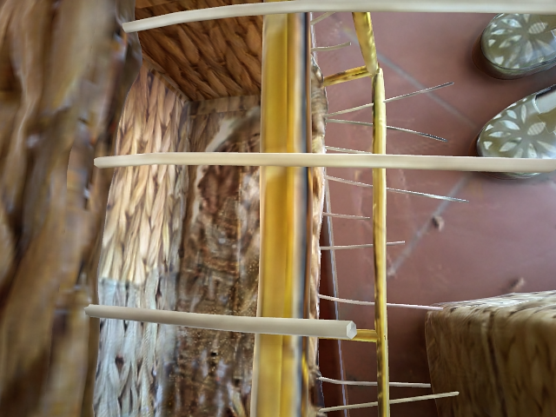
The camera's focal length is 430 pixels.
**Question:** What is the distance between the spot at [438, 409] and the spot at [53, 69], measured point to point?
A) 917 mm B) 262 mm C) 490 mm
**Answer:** C) 490 mm

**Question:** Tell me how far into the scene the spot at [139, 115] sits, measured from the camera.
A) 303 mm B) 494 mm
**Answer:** A) 303 mm

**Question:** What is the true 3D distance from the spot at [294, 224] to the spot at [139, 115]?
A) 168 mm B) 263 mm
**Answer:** B) 263 mm

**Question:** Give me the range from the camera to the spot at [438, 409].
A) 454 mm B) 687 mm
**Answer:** A) 454 mm

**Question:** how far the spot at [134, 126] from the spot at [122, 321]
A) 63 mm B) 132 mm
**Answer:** B) 132 mm

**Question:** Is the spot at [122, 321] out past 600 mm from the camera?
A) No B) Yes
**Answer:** A) No

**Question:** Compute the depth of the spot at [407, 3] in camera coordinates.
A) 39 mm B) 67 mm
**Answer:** B) 67 mm

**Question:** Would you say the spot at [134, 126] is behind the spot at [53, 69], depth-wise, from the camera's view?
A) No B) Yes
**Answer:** B) Yes

